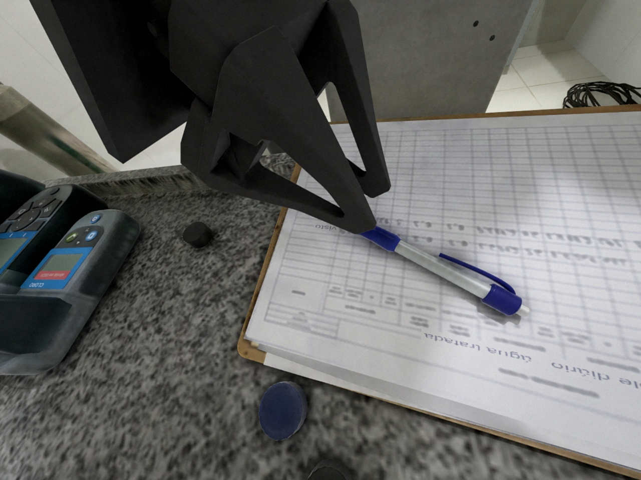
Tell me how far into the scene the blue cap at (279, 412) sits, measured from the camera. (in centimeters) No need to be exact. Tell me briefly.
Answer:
Roughly 12 centimetres from the viewpoint.
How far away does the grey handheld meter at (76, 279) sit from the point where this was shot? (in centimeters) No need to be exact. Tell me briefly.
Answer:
Close to 19 centimetres.
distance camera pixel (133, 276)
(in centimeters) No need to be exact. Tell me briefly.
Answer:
Looks like 21 centimetres.
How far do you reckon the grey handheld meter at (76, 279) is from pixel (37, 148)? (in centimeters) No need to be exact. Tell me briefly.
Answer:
~52 centimetres
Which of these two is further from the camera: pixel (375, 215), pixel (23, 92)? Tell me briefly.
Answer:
Pixel (23, 92) is deeper.
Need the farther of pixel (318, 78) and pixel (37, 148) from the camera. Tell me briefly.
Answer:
My answer is pixel (37, 148).
